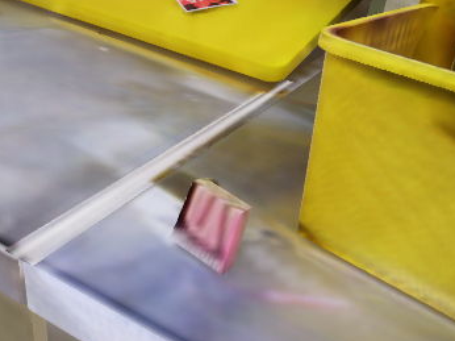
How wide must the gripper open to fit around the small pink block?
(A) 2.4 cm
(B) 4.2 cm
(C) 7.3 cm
B
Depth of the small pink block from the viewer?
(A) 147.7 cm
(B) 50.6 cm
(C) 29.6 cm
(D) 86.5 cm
C
